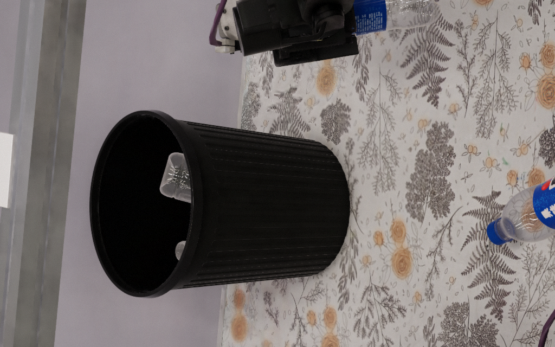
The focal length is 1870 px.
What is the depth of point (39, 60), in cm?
123.9
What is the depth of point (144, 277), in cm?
244.4
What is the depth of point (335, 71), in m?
2.51
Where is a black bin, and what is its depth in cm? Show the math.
Location: (238, 191)
Edge pixels: (89, 192), (344, 241)
Span in the image = sqrt((344 - 89)^2 + (241 - 192)^2) = 260 px
Physical span: about 34.2 cm
Depth = focal length * physical span / span in the image = 1870 * 34.2 / 260 = 246.0 cm
